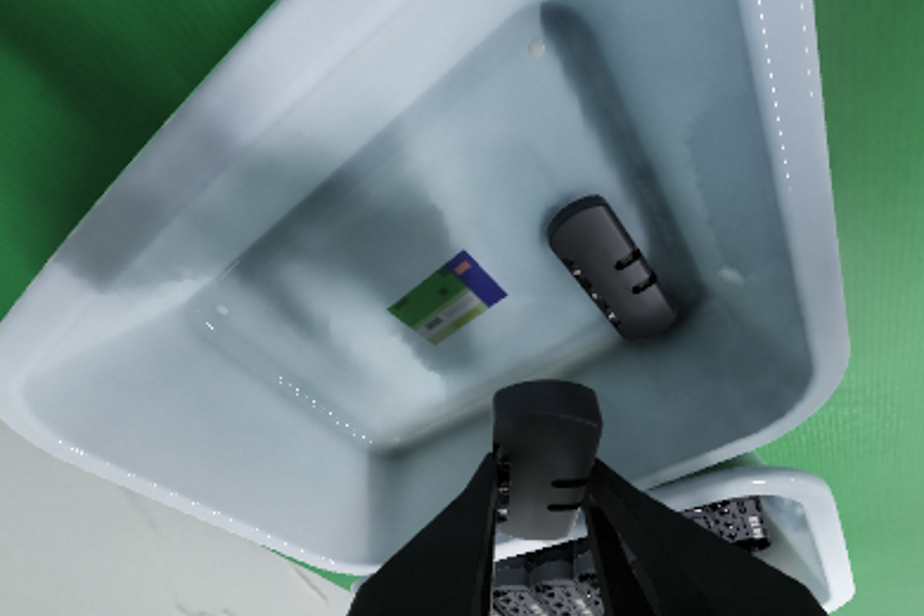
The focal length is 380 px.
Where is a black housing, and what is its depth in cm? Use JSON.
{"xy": [550, 441], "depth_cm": 10.7}
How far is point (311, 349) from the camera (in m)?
0.224
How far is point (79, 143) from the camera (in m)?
0.164
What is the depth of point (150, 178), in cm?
8.8
